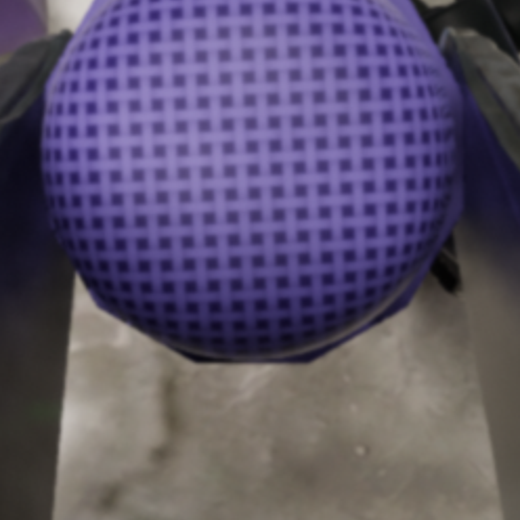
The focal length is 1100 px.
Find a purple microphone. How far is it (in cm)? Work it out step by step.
Pixel: (267, 196)
Opposite edges: (42, 150), (465, 150)
Size in pixels = 465 - 42 = 423 px
Actual size ≈ 4.2 cm
Depth = focal length × actual size / size in pixels = 1100 × 4.2 / 423 = 10.9 cm
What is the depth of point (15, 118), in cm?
11.3
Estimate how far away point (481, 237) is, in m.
0.123
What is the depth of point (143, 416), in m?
0.382
